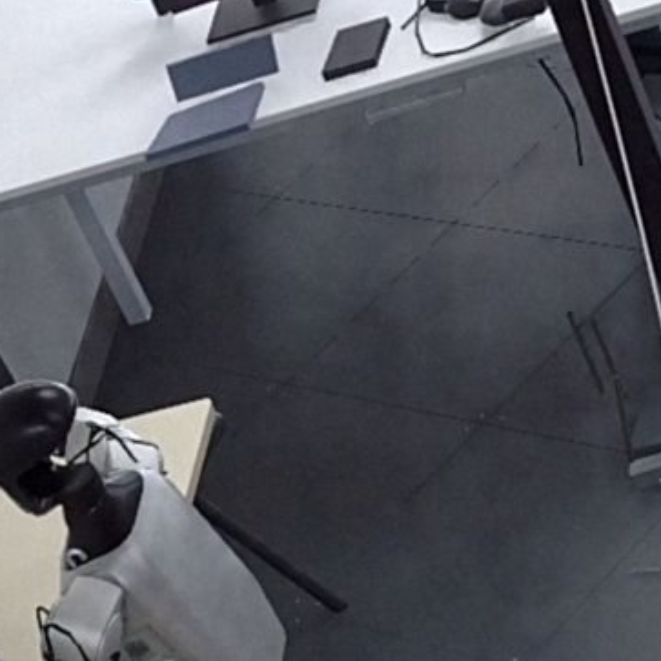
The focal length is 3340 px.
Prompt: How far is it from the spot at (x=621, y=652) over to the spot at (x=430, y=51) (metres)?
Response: 1.00 metres

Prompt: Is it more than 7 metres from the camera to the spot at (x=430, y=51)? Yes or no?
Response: no

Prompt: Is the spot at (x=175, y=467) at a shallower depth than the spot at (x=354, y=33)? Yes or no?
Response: yes

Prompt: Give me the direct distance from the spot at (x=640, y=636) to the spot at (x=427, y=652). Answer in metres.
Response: 0.37 metres

